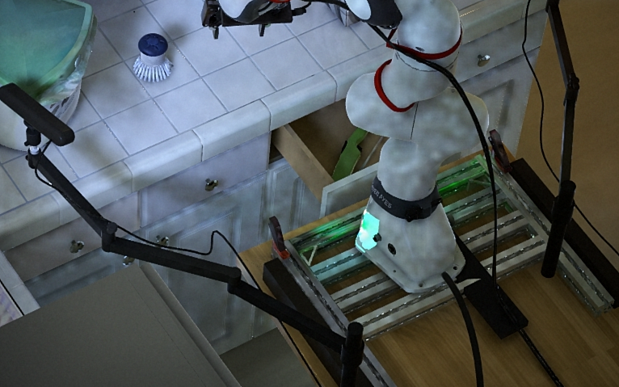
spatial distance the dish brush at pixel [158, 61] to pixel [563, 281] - 3.0 feet.
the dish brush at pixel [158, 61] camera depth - 14.1 feet.
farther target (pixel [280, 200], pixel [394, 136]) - Pixel [280, 200].
